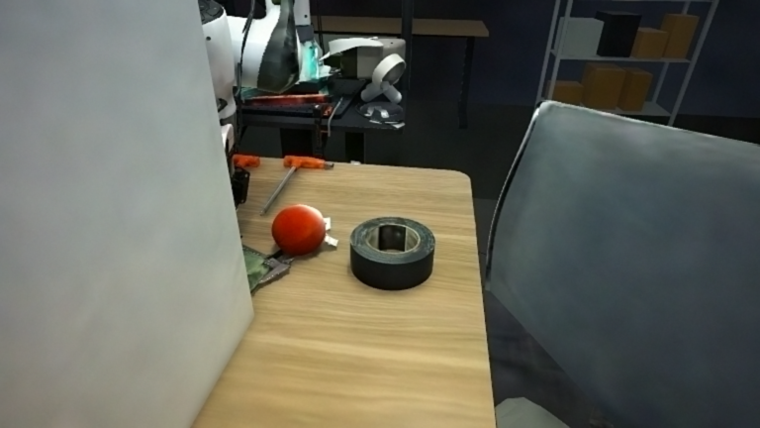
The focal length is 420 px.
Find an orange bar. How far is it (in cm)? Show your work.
Pixel: (316, 98)
Endpoints: (244, 101), (334, 98)
Apparent size = sqrt((334 - 244)^2 + (101 - 98)^2) = 90 px
True size: about 22.8 cm
Distance = focal length * true size / apparent size = 420 * 22.8 / 90 = 106.4 cm
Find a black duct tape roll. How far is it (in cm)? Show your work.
Pixel: (378, 233)
Endpoints: (350, 253), (434, 253)
Apparent size = 434 - 350 = 84 px
True size: about 12.2 cm
Distance = focal length * true size / apparent size = 420 * 12.2 / 84 = 61.0 cm
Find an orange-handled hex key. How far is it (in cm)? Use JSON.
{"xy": [297, 160], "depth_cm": 95.4}
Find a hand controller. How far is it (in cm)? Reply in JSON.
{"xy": [379, 71], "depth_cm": 102.2}
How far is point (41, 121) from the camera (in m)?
0.237
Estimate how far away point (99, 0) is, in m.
0.269
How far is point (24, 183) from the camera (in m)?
0.230
